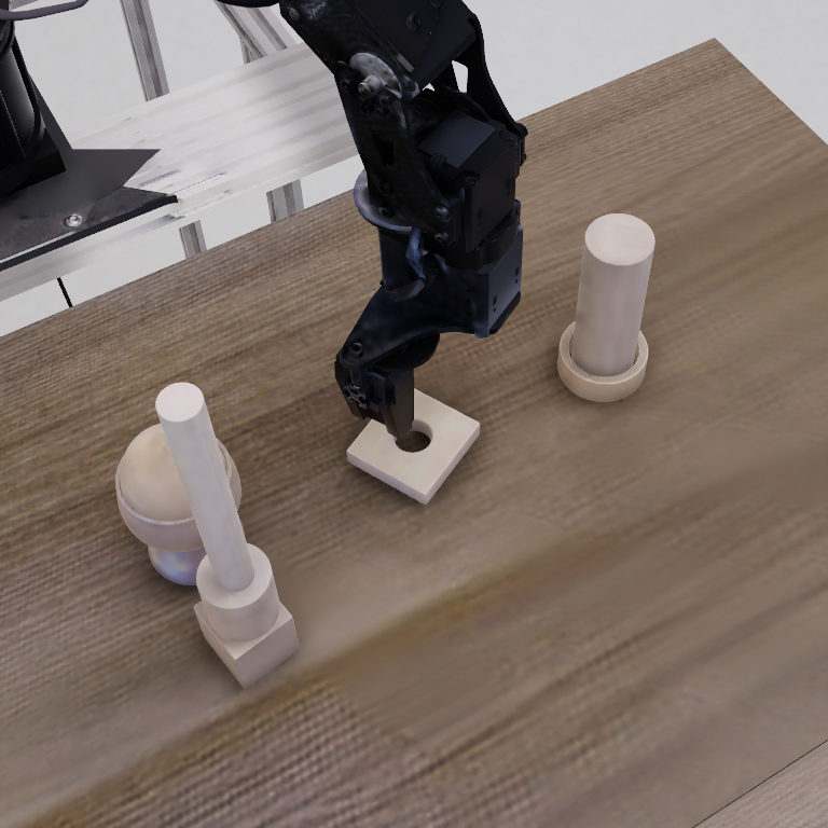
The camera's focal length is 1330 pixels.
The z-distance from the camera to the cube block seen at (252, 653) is 52.2 centimetres.
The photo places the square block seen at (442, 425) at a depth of 59.8 centimetres.
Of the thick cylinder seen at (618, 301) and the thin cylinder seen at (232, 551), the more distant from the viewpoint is the thick cylinder.
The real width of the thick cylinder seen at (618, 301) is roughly 2.8 centimetres.
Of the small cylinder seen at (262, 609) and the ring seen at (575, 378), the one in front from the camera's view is the small cylinder.
